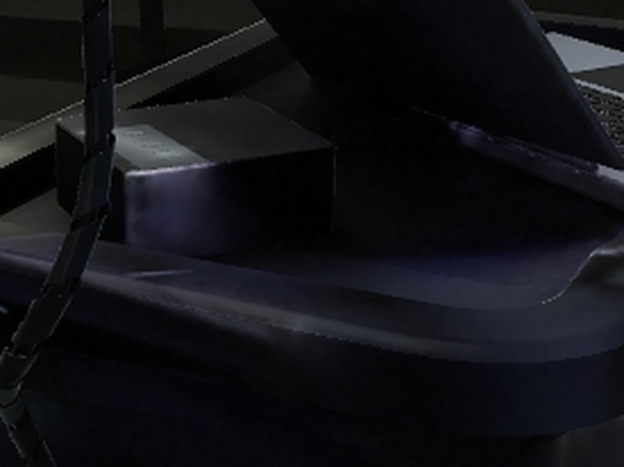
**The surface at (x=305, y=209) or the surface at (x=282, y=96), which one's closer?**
surface at (x=305, y=209)

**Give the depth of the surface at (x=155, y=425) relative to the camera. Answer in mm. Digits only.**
749

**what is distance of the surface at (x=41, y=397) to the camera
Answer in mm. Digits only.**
772

